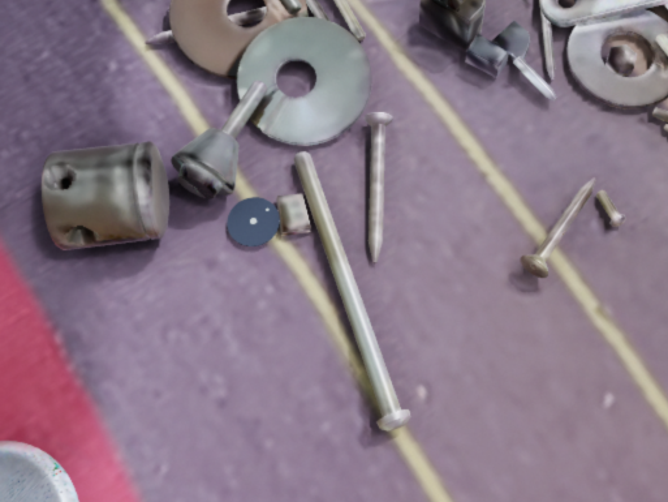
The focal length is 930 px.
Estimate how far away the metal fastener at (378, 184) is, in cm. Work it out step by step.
Real size ≈ 3.0 cm
Opposite edges: (378, 112), (378, 256)
Size in the image = 256 - 112 = 144 px
Depth = focal length * real size / size in the image = 930 * 3.0 / 144 = 19.4 cm
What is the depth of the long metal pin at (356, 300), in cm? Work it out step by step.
Real size ≈ 5.7 cm
Opposite edges: (309, 153), (397, 428)
Size in the image = sqrt((397 - 309)^2 + (428 - 153)^2) = 289 px
Depth = focal length * real size / size in the image = 930 * 5.7 / 289 = 18.3 cm
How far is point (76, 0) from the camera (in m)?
0.207
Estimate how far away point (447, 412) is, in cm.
17.0
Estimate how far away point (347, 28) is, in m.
0.206
